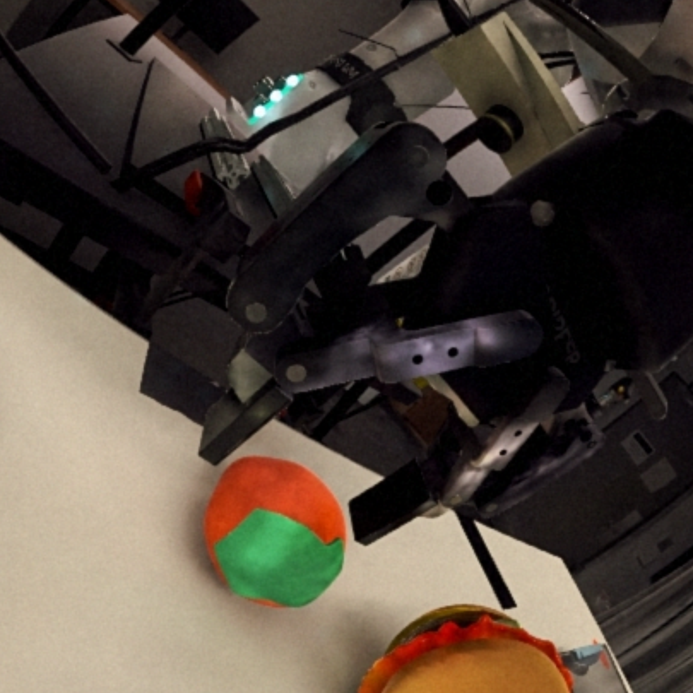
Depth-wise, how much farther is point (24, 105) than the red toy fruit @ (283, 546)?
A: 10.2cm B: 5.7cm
B
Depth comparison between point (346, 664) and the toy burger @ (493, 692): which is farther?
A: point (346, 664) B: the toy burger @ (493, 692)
A
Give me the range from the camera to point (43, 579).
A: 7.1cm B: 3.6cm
A
